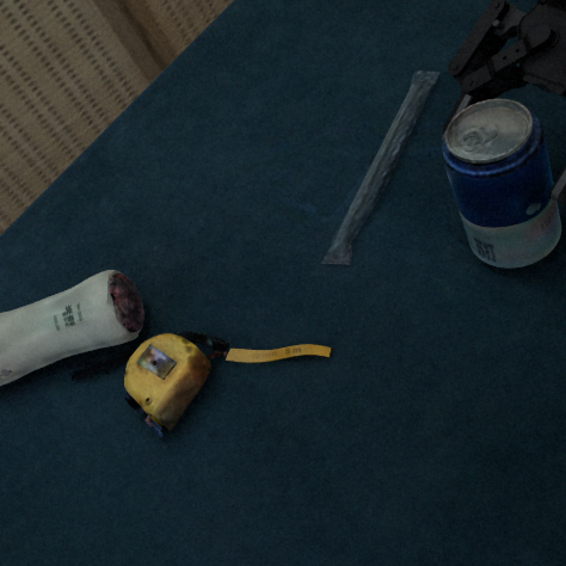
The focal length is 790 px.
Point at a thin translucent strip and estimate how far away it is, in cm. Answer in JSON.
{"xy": [361, 213], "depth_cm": 65.2}
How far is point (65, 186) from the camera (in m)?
0.898
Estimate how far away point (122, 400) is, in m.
0.664
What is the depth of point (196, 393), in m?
0.626
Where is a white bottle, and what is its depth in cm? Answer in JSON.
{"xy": [23, 334], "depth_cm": 68.8}
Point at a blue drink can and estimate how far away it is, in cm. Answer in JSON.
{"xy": [497, 198], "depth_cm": 50.6}
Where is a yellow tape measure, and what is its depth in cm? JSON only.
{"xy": [178, 363], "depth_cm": 61.8}
